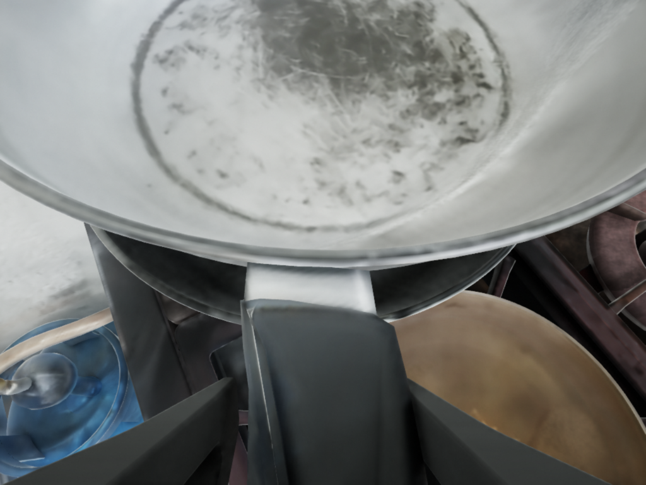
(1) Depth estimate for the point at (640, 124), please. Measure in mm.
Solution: 135 mm from the camera.
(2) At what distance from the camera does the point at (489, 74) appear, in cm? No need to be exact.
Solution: It's 23 cm away.
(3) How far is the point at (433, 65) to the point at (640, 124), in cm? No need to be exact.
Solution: About 13 cm.
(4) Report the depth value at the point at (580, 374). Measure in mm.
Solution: About 247 mm from the camera.
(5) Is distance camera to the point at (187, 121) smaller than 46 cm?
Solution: yes
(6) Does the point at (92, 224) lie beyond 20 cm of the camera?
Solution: no
